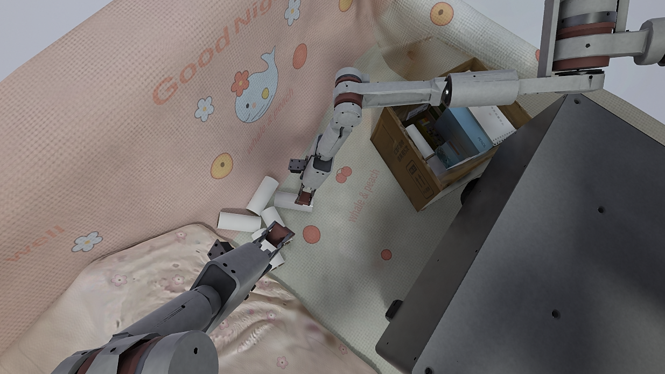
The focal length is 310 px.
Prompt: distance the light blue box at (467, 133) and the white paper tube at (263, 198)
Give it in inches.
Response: From the light blue box at (467, 133) to the white paper tube at (263, 198) it is 21.6 inches.

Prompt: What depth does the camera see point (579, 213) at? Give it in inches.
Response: Relative to the camera, point (579, 213) sits at a depth of 19.0 inches.

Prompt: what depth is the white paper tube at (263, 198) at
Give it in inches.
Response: Looking through the camera, the white paper tube at (263, 198) is about 31.8 inches away.

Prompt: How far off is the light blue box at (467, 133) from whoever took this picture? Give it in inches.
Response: The light blue box at (467, 133) appears at a camera distance of 31.7 inches.

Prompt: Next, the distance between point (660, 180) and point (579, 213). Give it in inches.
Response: Going straight from point (660, 180) to point (579, 213) covers 6.7 inches.

